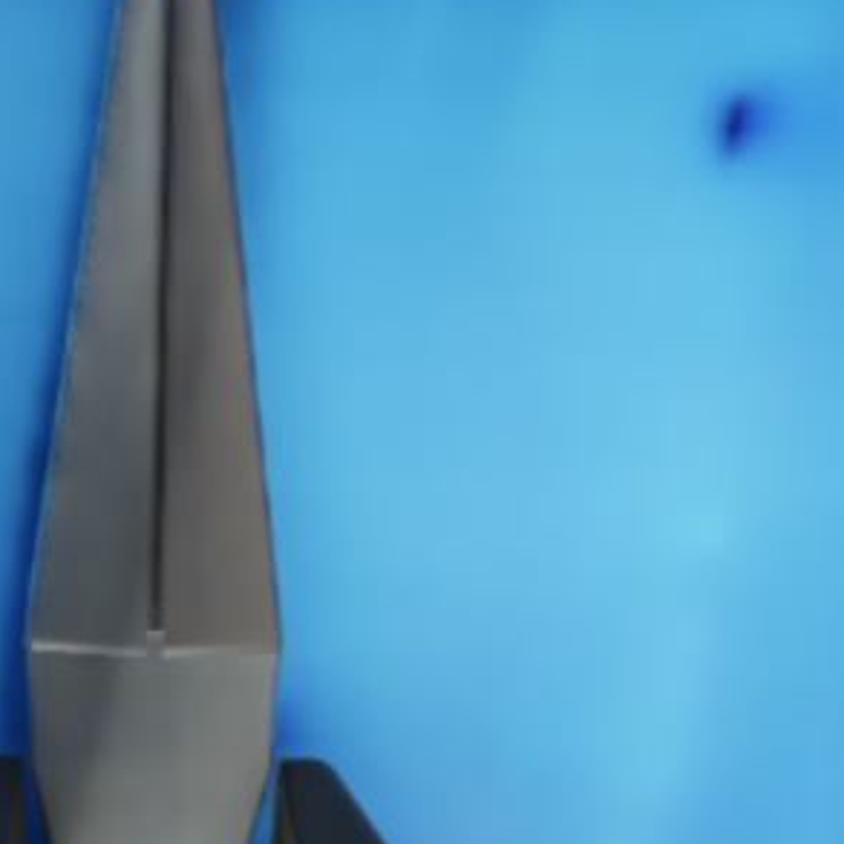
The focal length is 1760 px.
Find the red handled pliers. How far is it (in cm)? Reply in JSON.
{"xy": [148, 802], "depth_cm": 10.7}
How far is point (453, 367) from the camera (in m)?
0.119
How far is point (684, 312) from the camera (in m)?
0.117
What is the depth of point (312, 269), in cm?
11.6
